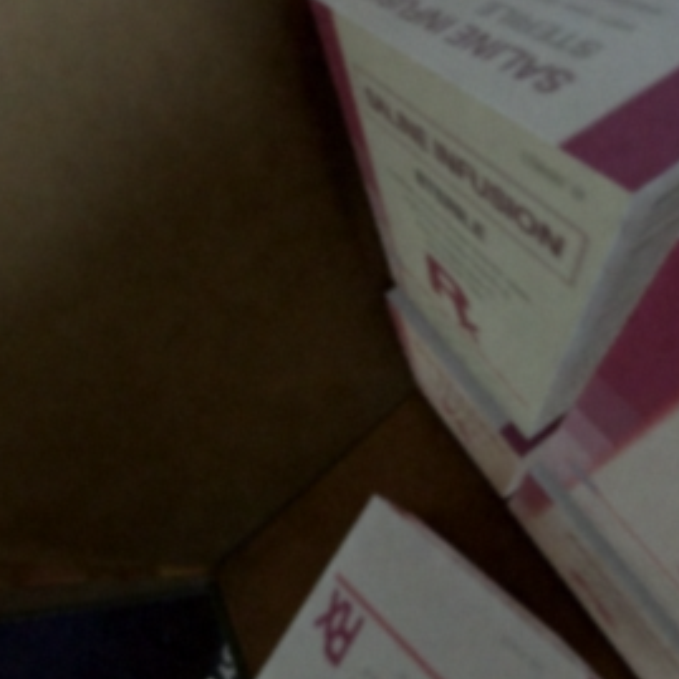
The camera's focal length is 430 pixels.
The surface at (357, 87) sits 81mm from the camera.
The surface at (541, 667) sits 119mm from the camera.
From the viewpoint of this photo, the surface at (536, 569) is 221mm away.
